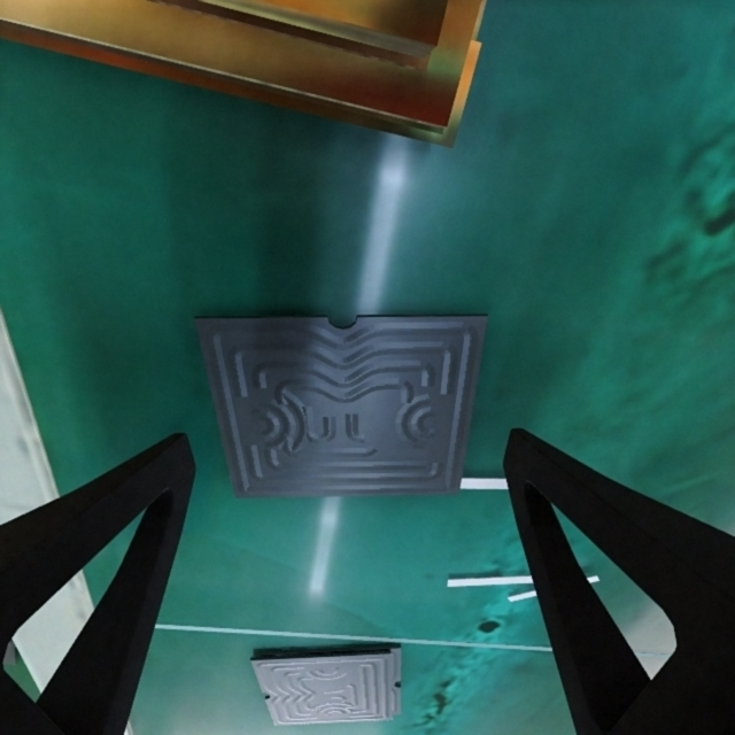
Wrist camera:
Teleop here — fingers closer to the grooved grey plate at (x=410, y=389) or the white strip at (x=527, y=578)?

The grooved grey plate

The point at (x=89, y=570): left or right of the hand?

Left

The point at (x=401, y=202) within 11 cm of the fingers' ends? True or false?

True

How far is the point at (x=89, y=570) in front of your fingers, counting only the direction they point?

About 1.9 cm

Does reaching the point at (x=286, y=164) mean moving the hand left or right?

Left

if the hand moves 3 cm straight ahead, does it still fall short of the point at (x=286, y=164)
True or false?

False

